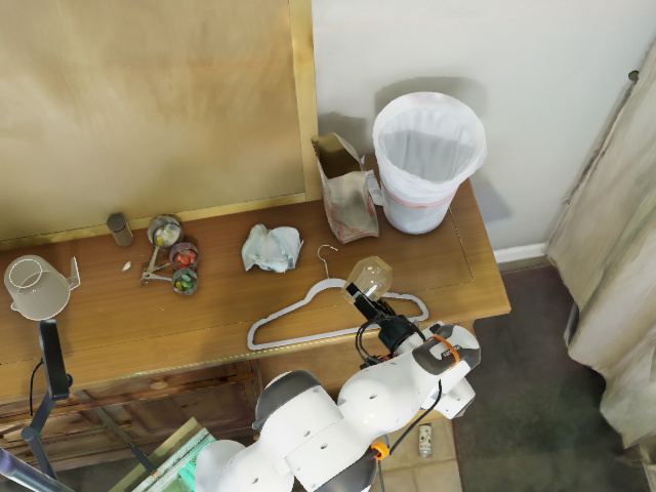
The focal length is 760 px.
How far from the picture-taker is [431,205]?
70.23 inches

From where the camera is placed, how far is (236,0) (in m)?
1.40

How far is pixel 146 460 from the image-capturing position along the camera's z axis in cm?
172.8

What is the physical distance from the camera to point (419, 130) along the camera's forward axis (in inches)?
72.08

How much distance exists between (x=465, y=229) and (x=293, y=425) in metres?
0.97

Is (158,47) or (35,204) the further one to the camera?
(35,204)

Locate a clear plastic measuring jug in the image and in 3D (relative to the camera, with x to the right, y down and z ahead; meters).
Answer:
(38, 290), at (-0.667, 0.103, 1.760)

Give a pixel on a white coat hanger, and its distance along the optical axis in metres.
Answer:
[330,282], 1.877 metres

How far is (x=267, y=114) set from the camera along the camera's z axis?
5.512 ft

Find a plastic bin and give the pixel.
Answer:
(443, 134)

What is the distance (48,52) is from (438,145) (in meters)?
0.91

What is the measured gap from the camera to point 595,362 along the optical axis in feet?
8.48

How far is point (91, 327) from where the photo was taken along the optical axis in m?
1.84

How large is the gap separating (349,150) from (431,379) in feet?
2.16

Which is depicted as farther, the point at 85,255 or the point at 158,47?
the point at 85,255

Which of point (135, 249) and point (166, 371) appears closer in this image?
point (166, 371)

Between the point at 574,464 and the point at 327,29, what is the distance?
1694mm

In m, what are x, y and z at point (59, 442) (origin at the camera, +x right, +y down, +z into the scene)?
(-0.797, 0.584, 2.272)

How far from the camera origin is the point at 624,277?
2.13m

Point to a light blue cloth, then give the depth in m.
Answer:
[270, 254], 1.895 m

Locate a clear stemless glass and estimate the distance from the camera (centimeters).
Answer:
[376,275], 162.8 centimeters

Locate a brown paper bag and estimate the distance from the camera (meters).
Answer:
(346, 181), 1.721 meters

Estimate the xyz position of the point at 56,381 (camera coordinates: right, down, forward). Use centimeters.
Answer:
(-54.1, 27.1, 152.5)
